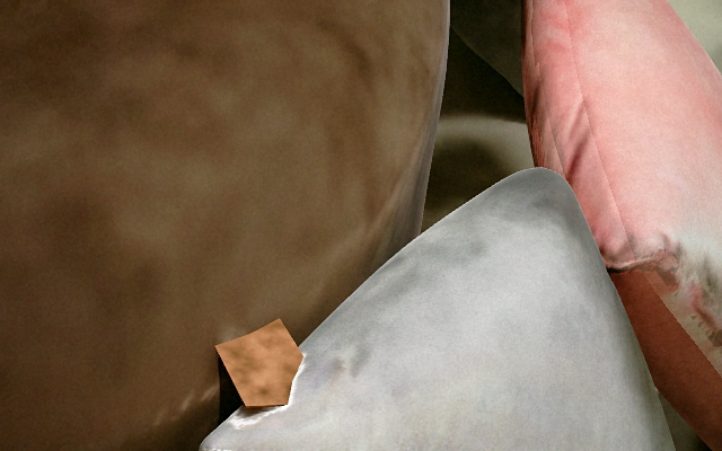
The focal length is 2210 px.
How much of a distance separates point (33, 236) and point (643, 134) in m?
0.339

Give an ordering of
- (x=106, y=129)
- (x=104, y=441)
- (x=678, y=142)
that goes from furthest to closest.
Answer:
1. (x=678, y=142)
2. (x=106, y=129)
3. (x=104, y=441)

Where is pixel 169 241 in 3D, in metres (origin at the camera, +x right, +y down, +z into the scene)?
(-0.085, 0.007, 0.985)

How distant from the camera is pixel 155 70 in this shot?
3.425ft

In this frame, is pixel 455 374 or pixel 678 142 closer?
pixel 455 374

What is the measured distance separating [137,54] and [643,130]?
27.3 centimetres

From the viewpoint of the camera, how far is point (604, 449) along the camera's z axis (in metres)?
1.028

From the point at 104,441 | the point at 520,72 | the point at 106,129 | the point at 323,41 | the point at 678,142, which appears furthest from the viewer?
the point at 520,72

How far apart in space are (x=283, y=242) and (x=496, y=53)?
63.7 cm

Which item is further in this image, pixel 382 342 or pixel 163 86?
pixel 163 86

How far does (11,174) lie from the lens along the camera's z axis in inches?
39.39

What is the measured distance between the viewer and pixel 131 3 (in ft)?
3.533

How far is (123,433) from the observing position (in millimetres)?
952

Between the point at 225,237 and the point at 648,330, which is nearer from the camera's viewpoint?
the point at 225,237

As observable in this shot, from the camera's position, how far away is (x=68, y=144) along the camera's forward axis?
101.1cm

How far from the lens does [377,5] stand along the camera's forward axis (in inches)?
43.94

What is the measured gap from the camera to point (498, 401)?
3.211 ft

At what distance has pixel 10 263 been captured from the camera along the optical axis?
972 mm

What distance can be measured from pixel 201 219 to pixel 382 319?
0.308 feet

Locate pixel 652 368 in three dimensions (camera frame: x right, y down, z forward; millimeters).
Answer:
(158, 77, 1195)

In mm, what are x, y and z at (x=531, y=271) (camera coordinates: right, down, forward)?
(79, 21, 1027)

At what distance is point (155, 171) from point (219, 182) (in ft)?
0.097

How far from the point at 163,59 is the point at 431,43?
0.158 metres
